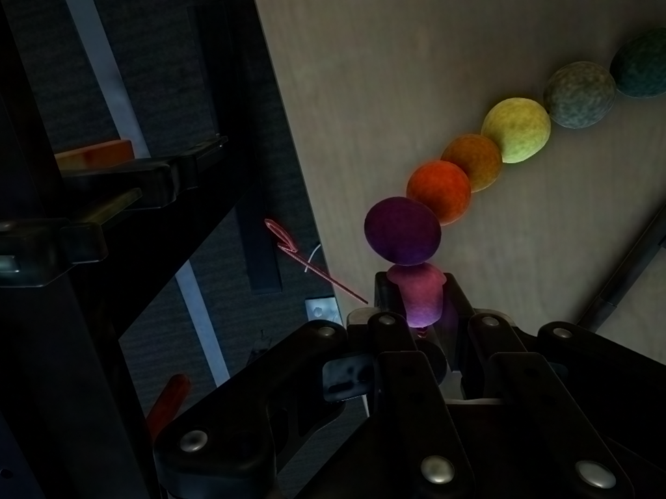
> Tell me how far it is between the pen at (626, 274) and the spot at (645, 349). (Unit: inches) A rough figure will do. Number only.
2
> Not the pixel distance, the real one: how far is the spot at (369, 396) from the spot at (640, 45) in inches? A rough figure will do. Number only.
7
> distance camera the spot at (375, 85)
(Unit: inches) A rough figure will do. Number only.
8
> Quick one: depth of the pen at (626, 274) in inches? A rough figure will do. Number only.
8
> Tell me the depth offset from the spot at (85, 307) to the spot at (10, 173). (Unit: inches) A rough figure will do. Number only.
-1
